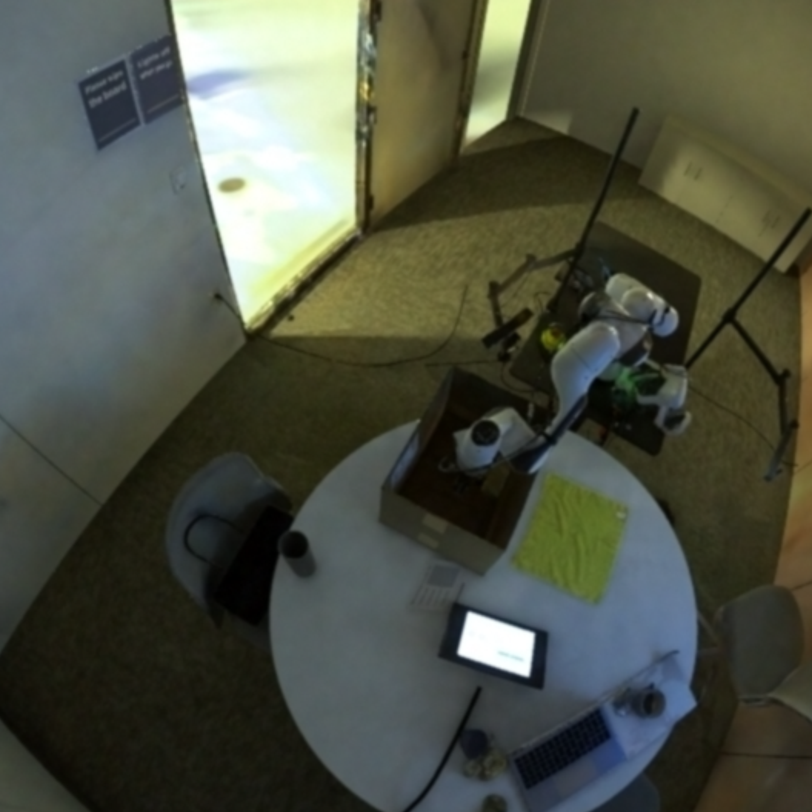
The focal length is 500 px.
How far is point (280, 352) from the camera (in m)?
2.606
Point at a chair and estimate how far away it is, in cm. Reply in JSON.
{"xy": [775, 645], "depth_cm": 159.2}
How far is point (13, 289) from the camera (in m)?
1.172
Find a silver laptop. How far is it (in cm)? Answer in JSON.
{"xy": [542, 765], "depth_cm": 119.2}
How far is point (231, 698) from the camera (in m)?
1.846
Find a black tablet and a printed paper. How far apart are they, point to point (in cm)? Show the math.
Black tablet: at (465, 632), depth ≈ 130.5 cm
Printed paper: at (445, 586), depth ≈ 141.7 cm
Difference in the image plane ≈ 11.6 cm
Depth difference = 141.7 − 130.5 = 11.2 cm
Straight-line distance = √(difference in the image plane² + depth difference²) = √(11.6² + 11.2²) = 16.1 cm
